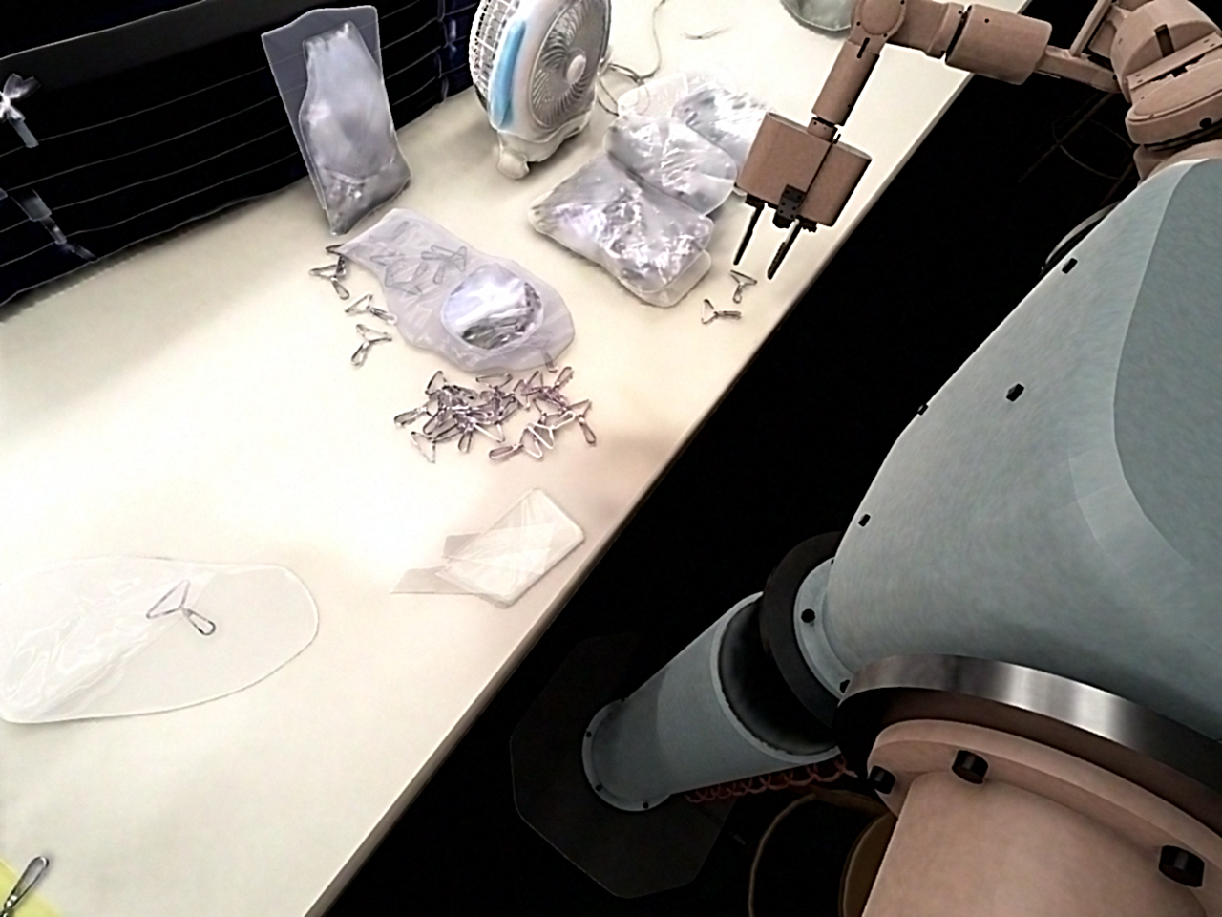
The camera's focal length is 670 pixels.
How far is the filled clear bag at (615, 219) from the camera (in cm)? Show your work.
True span ≈ 25.5 cm
Edges: (560, 183), (702, 276)
Apparent span = sqrt((702 - 560)^2 + (276 - 183)^2) = 170 px
Depth = focal length * true span / apparent span = 670 * 25.5 / 170 = 100.5 cm
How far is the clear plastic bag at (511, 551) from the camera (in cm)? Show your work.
True span ≈ 13.1 cm
Edges: (475, 585), (558, 509)
Apparent span = sqrt((558 - 475)^2 + (585 - 509)^2) = 113 px
Depth = focal length * true span / apparent span = 670 * 13.1 / 113 = 77.7 cm
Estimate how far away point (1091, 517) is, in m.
0.213
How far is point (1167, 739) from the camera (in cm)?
19.5
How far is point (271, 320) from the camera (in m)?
0.857
